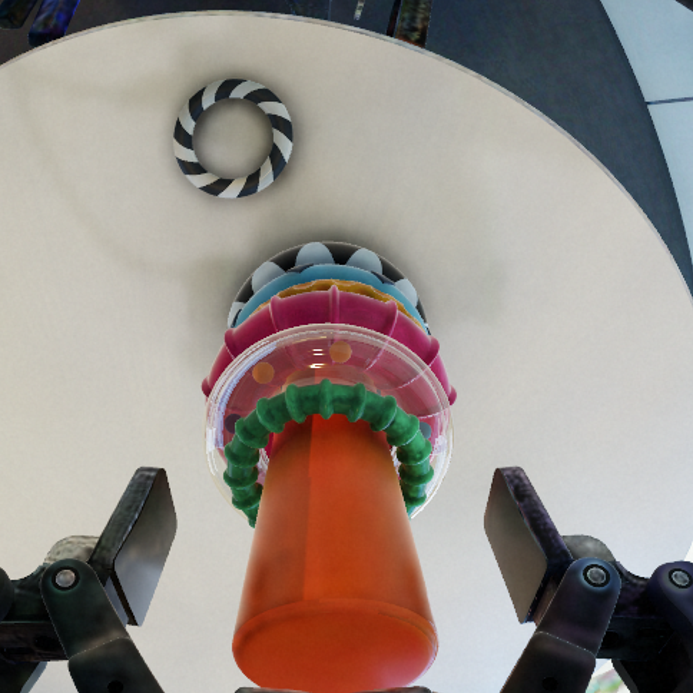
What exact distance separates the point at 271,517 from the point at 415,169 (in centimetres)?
18.6

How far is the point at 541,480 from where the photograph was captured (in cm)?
30.3

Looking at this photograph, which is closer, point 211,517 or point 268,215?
point 268,215

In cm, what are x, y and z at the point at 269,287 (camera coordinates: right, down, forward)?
(-3.3, -2.6, 20.1)

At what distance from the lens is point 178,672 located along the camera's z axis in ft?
1.28

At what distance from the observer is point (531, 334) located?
0.26 metres

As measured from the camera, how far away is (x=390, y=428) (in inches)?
5.07

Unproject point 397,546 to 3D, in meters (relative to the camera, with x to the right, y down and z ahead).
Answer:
(0.011, 0.041, 0.091)

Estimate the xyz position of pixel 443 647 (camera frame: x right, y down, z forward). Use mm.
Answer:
(92, 283, 378)

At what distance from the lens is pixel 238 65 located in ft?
0.66

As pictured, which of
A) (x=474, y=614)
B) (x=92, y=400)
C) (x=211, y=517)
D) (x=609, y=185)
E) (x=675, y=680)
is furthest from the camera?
(x=474, y=614)

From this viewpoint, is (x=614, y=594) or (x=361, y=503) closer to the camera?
(x=614, y=594)

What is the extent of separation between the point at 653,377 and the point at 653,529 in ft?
0.53

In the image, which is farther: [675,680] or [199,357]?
[199,357]

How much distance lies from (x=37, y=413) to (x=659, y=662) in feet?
1.12

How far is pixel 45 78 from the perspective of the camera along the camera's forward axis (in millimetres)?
195

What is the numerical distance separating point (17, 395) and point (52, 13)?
25.8 cm

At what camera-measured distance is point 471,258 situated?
0.801 ft

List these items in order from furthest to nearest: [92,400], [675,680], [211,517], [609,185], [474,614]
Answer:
1. [474,614]
2. [211,517]
3. [92,400]
4. [609,185]
5. [675,680]

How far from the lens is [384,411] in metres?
0.13

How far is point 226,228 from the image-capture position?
23.3 centimetres

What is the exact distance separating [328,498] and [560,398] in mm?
228

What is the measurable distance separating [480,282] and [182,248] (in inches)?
6.34
